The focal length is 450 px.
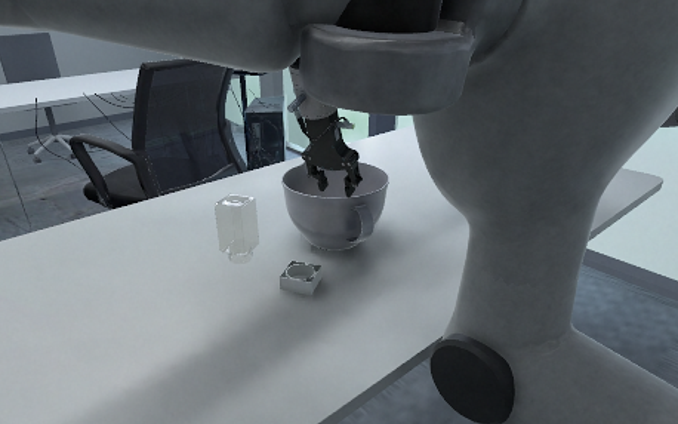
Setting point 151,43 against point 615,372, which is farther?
point 615,372

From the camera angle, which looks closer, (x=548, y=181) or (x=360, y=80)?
(x=360, y=80)

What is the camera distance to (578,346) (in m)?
0.487

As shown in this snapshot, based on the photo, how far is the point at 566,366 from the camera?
1.538ft

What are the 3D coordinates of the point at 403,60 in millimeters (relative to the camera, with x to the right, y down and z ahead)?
(31, -74, 233)

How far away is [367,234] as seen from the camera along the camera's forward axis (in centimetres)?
79.8

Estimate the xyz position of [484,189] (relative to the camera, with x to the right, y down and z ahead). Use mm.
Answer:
(121, -18, 399)

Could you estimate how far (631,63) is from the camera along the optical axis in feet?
1.013

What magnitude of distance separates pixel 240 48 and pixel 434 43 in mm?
104

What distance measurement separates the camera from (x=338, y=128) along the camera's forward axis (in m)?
0.666

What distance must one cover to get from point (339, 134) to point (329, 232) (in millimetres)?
214

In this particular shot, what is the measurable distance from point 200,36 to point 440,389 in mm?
468

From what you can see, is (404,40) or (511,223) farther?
(511,223)

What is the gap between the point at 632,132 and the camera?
0.367 meters

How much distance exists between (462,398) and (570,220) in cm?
23.3

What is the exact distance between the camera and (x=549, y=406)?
45.8 centimetres

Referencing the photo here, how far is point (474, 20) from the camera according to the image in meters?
0.255
